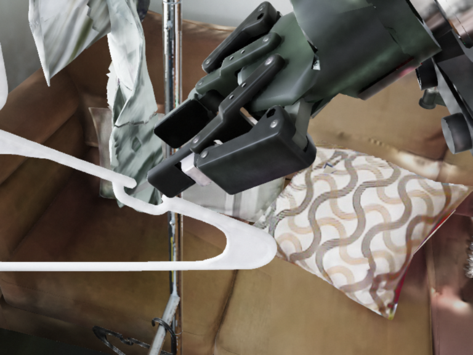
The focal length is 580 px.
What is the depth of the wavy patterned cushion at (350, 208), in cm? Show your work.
Real span ≈ 40.4 cm
Edges: (293, 177), (419, 247)
Span in pixels = √((419 − 293)² + (247 − 177)²) = 144 px
Distance from the camera = focal length × real span / span in pixels = 580 × 40.4 / 144 = 162.7 cm
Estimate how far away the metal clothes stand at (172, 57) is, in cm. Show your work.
Real span ≈ 2.5 cm
Edges: (163, 57), (182, 57)
Span in pixels = 182 − 163 = 19 px
Distance from the camera = focal length × real span / span in pixels = 580 × 2.5 / 19 = 76.3 cm
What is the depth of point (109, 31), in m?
0.512
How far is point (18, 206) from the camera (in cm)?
170.1
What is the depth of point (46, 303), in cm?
159.4
